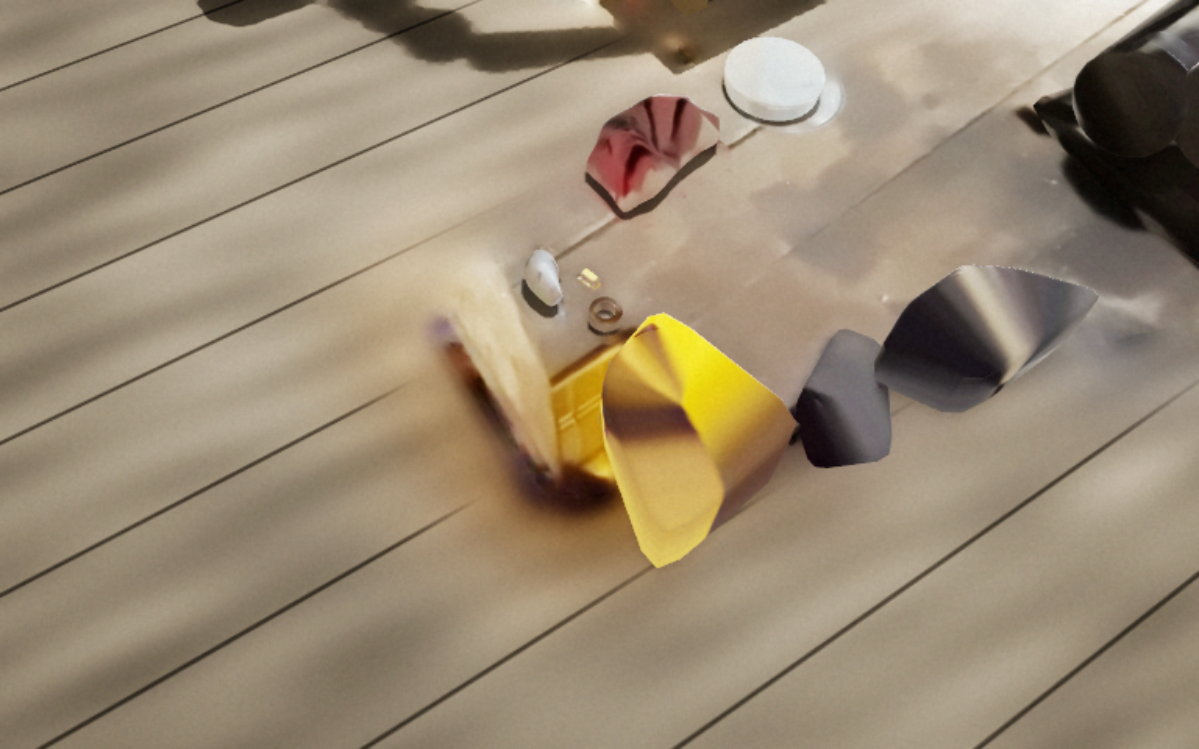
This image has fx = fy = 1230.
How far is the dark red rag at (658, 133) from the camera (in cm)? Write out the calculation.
True span ≈ 19.0 cm
Endpoints: (601, 184), (694, 103)
Apparent span = √((694 - 601)² + (184 - 103)²) = 123 px
Distance from the camera = focal length × true span / apparent span = 1230 × 19.0 / 123 = 190.0 cm
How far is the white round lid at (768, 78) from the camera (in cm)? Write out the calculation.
True span ≈ 16.0 cm
Endpoints: (724, 78), (825, 78)
Apparent span = 825 - 724 = 101 px
Distance from the camera = focal length × true span / apparent span = 1230 × 16.0 / 101 = 194.9 cm
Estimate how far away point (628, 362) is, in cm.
151.4
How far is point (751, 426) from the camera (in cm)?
147.6
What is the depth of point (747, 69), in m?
1.916
